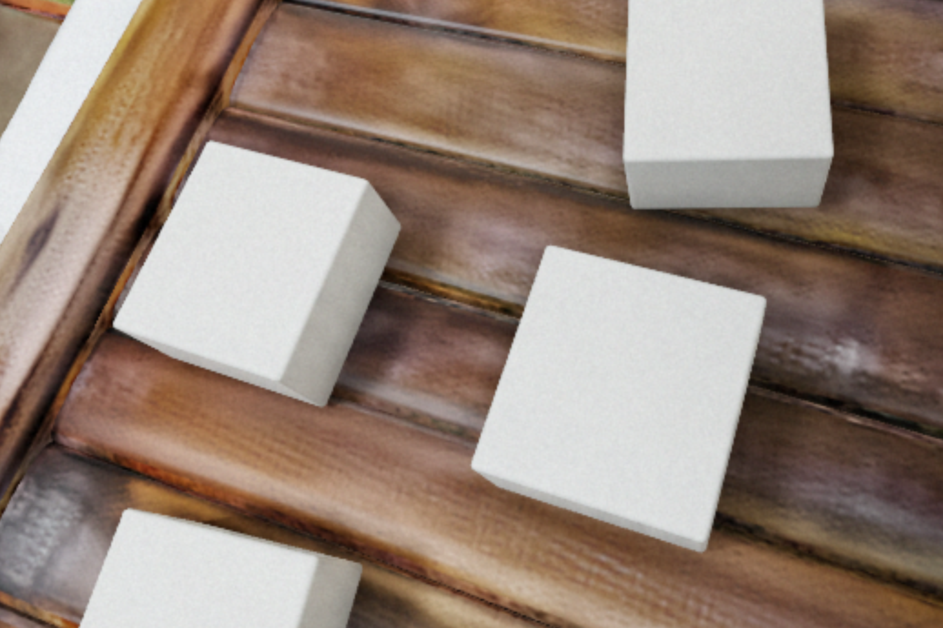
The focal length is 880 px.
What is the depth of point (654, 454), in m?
0.17
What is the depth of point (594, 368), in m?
0.18
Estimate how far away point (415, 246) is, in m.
0.22
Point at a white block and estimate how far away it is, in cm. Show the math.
Position in the image: (736, 70)
Endpoints: (626, 94), (830, 91)
Span in pixels = √((830 − 626)² + (94 − 91)²) = 204 px
Real span ≈ 4.4 cm
Distance = focal length × real span ÷ span in pixels = 880 × 4.4 ÷ 204 = 19.0 cm
